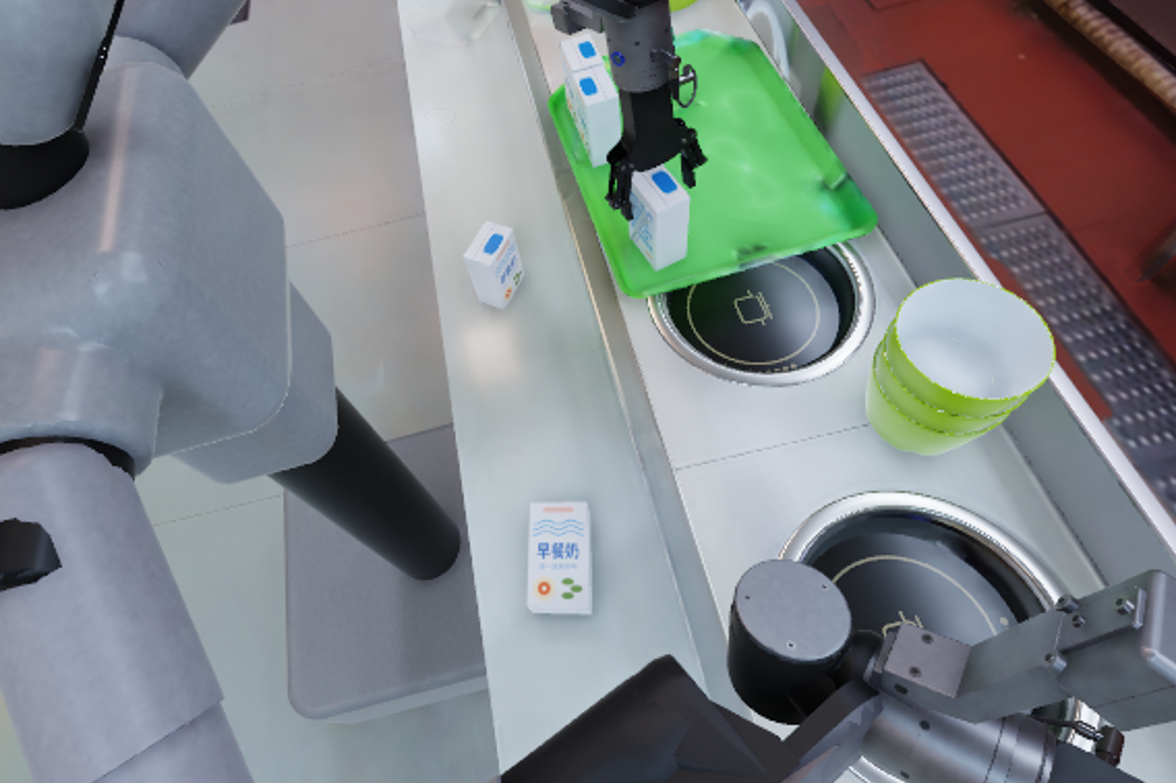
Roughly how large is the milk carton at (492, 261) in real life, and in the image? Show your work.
Physical size: about 12.0 cm
Endpoints: (483, 223), (504, 308)
Size in the image = sqrt((504 - 483)^2 + (308 - 223)^2) = 88 px
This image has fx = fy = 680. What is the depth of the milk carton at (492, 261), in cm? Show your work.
Depth = focal length * physical size / size in the image = 680 * 12.0 / 88 = 92.7 cm
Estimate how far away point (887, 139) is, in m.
0.72
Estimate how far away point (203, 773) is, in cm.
34.3
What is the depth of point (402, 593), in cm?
125.8
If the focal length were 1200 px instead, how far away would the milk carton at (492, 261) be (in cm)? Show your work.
Depth = focal length * physical size / size in the image = 1200 * 12.0 / 88 = 163.6 cm
